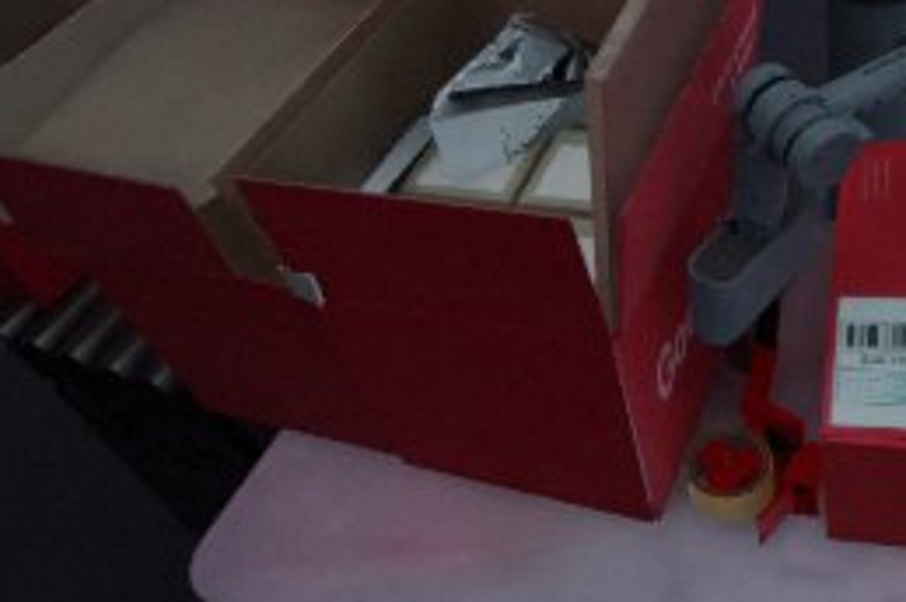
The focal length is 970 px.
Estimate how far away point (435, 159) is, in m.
1.01
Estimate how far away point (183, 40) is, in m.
1.13
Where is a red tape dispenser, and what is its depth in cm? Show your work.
Position in the image: (764, 467)
Edge pixels: (685, 473), (804, 426)
Apparent size = √((804 - 685)² + (473 - 426)²) = 128 px
True size ≈ 13.2 cm
Distance = focal length × true size / apparent size = 970 × 13.2 / 128 = 100.0 cm
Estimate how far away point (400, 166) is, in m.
0.97
